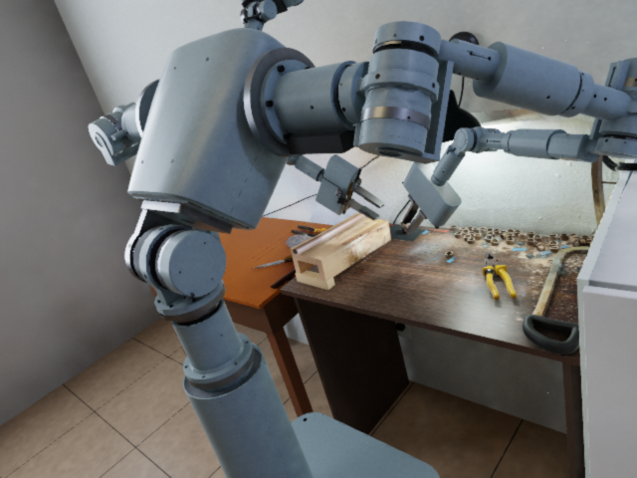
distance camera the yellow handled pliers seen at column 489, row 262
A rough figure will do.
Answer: 1.2m.
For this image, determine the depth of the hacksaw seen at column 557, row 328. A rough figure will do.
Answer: 0.9m.
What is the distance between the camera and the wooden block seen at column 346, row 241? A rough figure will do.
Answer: 1.4m.
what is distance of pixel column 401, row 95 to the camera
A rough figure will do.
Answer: 0.6m.
